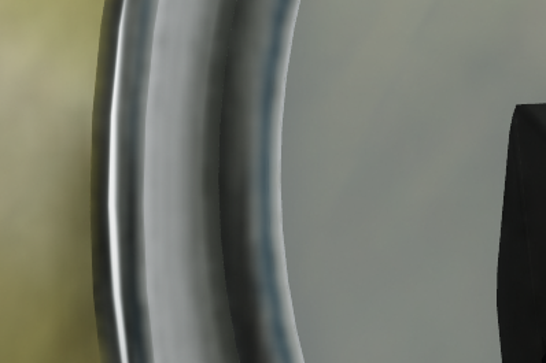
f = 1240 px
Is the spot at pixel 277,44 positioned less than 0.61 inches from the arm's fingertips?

no

